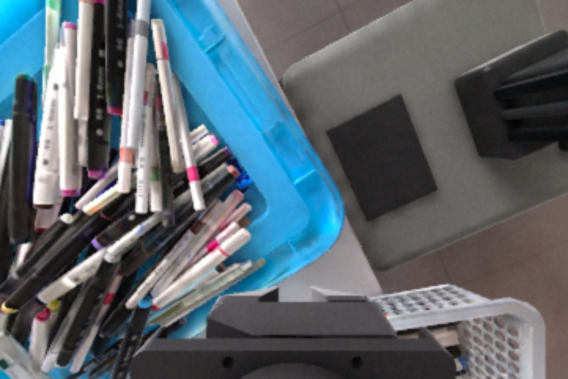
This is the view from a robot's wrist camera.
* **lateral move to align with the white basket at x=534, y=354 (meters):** 0.21 to the right
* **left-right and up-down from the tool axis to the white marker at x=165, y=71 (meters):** 0.11 to the left, then 0.18 up
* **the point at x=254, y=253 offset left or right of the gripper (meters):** 0.04 to the left
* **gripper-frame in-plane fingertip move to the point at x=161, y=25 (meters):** 0.12 to the left, then 0.22 up
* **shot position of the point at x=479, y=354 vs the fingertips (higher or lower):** lower
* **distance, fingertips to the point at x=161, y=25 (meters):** 0.25
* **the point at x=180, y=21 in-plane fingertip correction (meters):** 0.10 to the left, then 0.22 up
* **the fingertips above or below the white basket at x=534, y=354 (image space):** above
